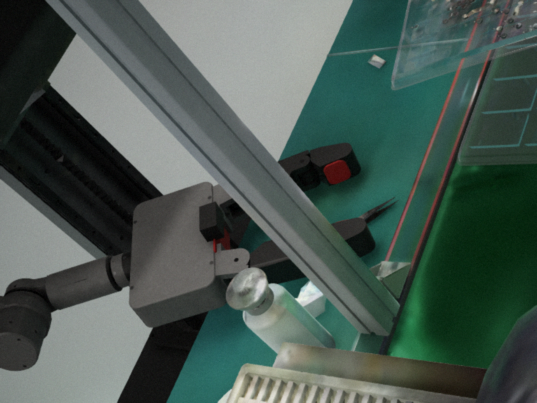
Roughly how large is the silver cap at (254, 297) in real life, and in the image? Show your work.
Actual size: about 4.9 cm
Edges: (234, 277), (267, 309)
Size in the image = sqrt((267 - 234)^2 + (309 - 277)^2) = 46 px
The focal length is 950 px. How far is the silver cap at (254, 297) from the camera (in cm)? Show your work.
Depth = focal length * actual size / size in the image = 950 * 4.9 / 46 = 101.2 cm
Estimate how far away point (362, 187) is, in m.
1.188
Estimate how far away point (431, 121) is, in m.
1.192
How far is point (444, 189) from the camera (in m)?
1.108
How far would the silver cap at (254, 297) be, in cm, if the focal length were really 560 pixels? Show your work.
Depth = focal length * actual size / size in the image = 560 * 4.9 / 46 = 59.7 cm
